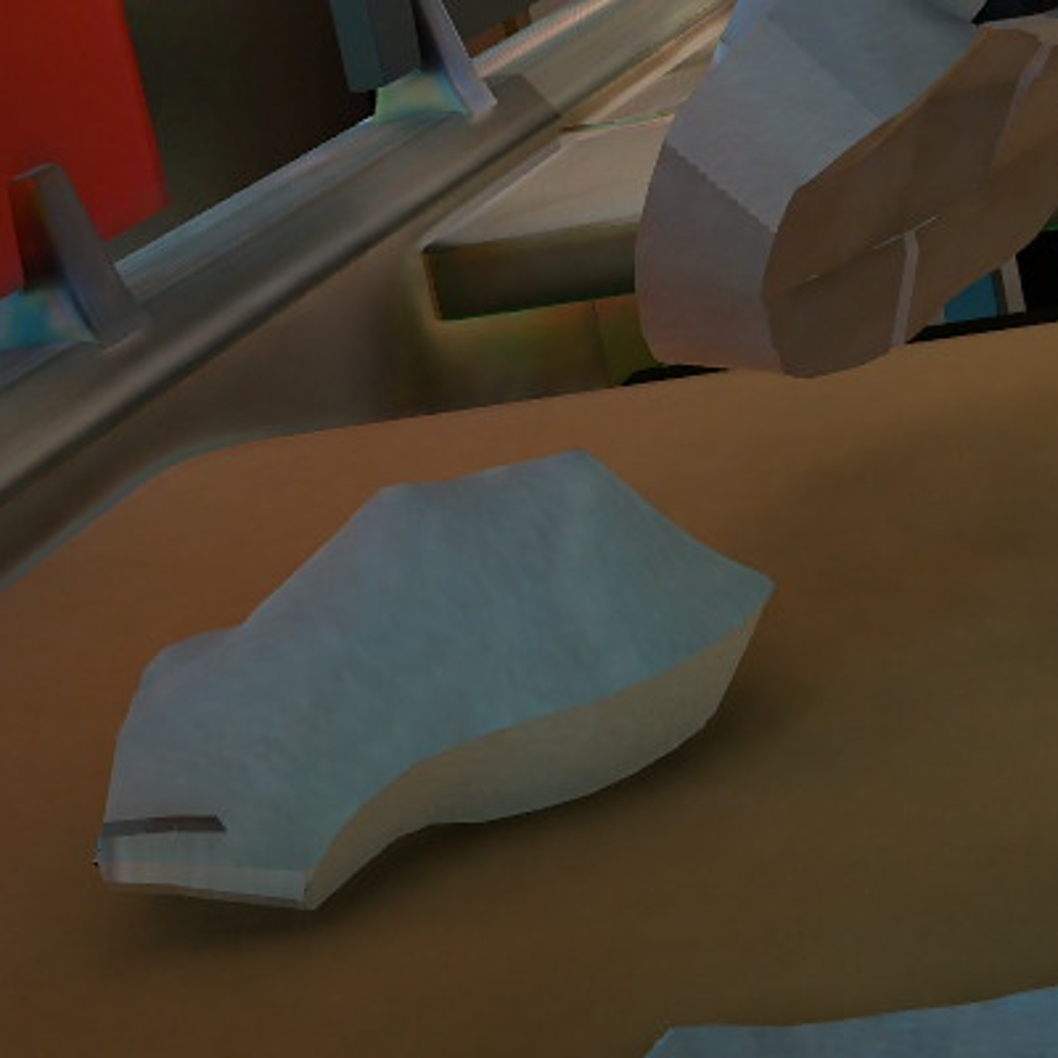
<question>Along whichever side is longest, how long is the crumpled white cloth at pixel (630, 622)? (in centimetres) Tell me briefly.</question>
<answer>16.6 cm.</answer>
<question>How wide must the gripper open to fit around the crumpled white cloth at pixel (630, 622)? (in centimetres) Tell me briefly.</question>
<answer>8.3 cm</answer>
